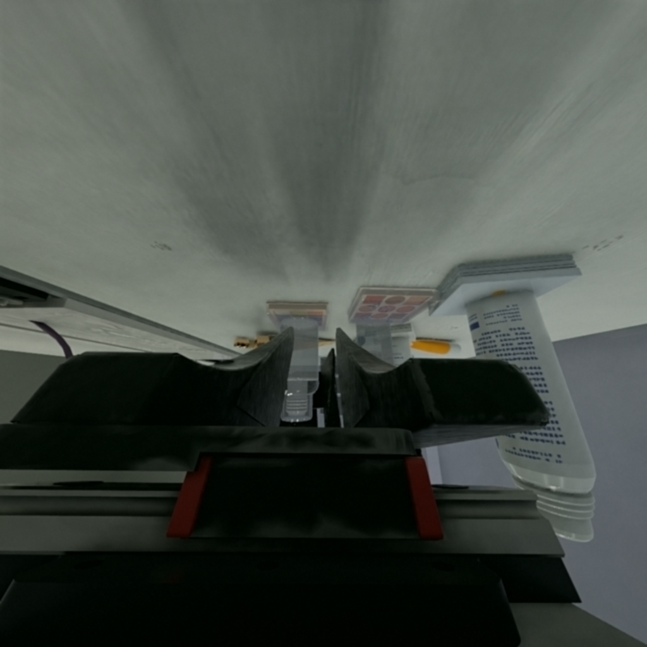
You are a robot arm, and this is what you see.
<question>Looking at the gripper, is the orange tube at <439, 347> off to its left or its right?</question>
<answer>Easy: right.</answer>
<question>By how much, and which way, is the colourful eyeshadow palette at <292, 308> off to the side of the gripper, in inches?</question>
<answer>From here, 1.0 in to the left.</answer>
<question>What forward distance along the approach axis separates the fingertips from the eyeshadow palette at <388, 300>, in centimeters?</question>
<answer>About 3.5 cm.</answer>
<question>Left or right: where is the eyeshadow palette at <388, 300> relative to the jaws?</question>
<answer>My answer: right.</answer>
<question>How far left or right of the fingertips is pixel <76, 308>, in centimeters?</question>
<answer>24.8 cm to the left.</answer>
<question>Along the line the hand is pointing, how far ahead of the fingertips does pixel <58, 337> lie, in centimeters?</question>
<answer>I'd say 4.2 cm.</answer>
